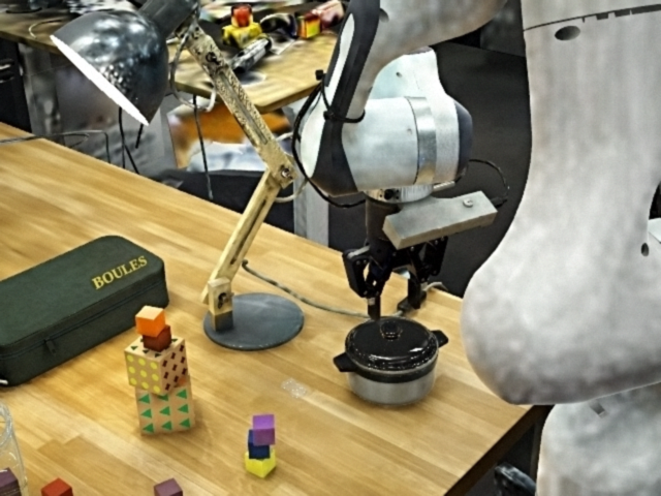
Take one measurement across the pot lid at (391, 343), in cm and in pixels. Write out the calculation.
Physical size ~ 12.2 cm
Edges: (344, 343), (436, 343)
Size in the image = 436 - 344 = 92 px
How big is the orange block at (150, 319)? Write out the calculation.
Physical size ~ 3.6 cm
Edges: (150, 307), (150, 336)
Size in the image = 336 - 307 = 29 px
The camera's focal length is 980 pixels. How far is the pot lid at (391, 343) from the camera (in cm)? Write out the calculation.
Depth = focal length * physical size / size in the image = 980 * 12.2 / 92 = 130.0 cm
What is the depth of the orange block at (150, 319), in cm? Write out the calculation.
Depth = focal length * physical size / size in the image = 980 * 3.6 / 29 = 121.7 cm
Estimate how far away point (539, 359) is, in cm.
59.9
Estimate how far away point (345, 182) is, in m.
1.019
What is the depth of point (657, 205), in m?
0.767
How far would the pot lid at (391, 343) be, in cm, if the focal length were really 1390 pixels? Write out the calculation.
Depth = focal length * physical size / size in the image = 1390 * 12.2 / 92 = 184.3 cm
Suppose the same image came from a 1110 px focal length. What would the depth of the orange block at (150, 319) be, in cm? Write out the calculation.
Depth = focal length * physical size / size in the image = 1110 * 3.6 / 29 = 137.8 cm
